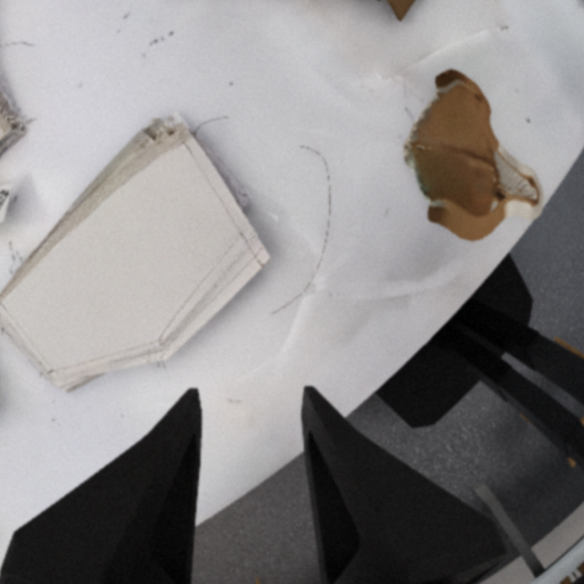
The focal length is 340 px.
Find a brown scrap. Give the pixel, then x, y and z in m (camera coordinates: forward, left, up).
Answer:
[469,158], at (0.183, -0.113, 0.085)

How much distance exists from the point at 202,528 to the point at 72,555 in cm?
176.9

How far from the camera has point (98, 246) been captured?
0.162 metres

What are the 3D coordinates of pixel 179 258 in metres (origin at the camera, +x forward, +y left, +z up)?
(0.170, 0.059, 0.018)

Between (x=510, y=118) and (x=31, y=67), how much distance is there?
0.330 m

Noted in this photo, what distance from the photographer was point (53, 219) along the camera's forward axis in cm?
16.8

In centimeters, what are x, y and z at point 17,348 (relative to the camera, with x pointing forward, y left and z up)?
(17.5, 18.8, -3.6)

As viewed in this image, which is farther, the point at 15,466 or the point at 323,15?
the point at 15,466

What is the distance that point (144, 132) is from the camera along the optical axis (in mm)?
159

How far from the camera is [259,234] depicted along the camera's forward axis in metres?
0.188

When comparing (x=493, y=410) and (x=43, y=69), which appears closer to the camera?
(x=43, y=69)

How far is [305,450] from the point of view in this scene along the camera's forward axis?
0.328ft

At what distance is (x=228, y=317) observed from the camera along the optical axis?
7.76 inches

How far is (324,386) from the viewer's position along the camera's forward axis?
0.216 metres

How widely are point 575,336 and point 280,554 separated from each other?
1962mm

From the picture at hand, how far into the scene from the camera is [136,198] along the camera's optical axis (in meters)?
0.159

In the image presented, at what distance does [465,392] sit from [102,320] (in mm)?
1126
